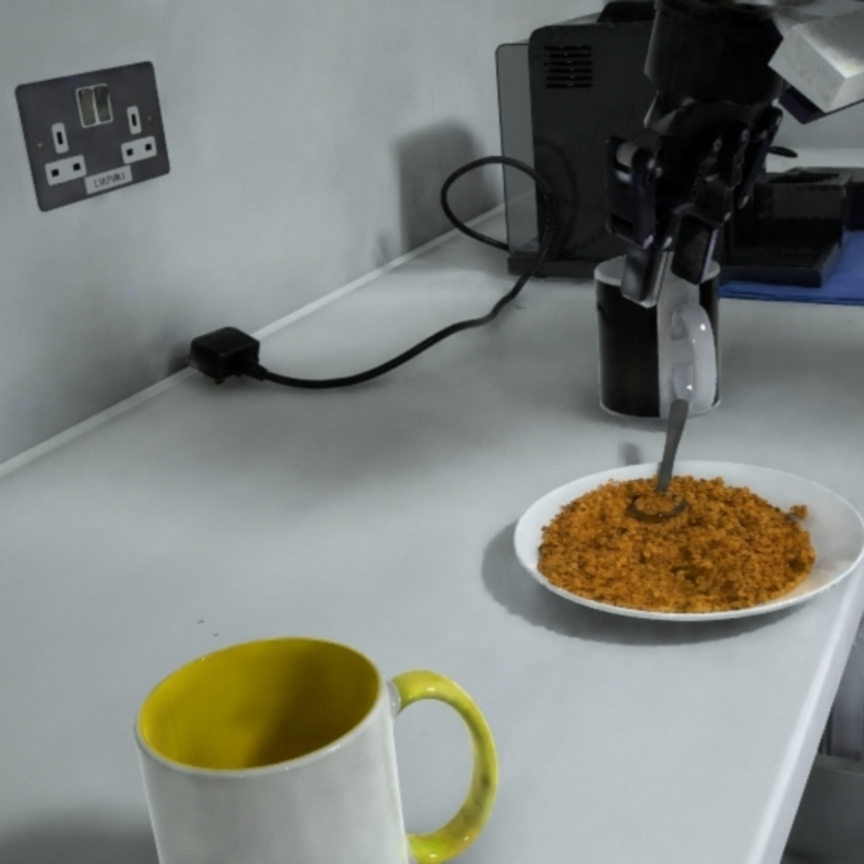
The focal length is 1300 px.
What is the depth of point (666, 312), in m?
0.88
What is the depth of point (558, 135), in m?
1.22
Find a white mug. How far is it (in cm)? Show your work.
Location: (318, 732)
Edges: (136, 750), (494, 750)
Span in pixels = 494 - 136 = 358 px
Physical span ≈ 12.5 cm
Distance from the camera = focal length × physical span / span in pixels = 1300 × 12.5 / 358 = 45.4 cm
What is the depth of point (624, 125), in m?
1.20
